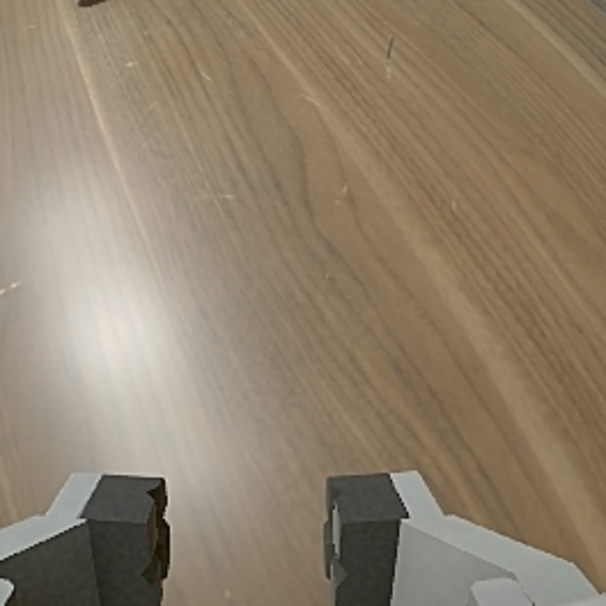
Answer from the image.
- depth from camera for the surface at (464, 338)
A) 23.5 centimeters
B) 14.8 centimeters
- A) 23.5 centimeters
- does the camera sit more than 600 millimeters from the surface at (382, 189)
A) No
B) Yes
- A) No
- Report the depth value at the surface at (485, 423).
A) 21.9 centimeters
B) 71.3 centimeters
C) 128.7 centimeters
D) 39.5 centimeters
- A) 21.9 centimeters
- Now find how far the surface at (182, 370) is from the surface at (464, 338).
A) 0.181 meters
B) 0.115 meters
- B) 0.115 meters
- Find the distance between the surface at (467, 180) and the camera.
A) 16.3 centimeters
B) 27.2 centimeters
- B) 27.2 centimeters
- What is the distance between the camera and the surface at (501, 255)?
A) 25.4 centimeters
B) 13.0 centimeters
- A) 25.4 centimeters
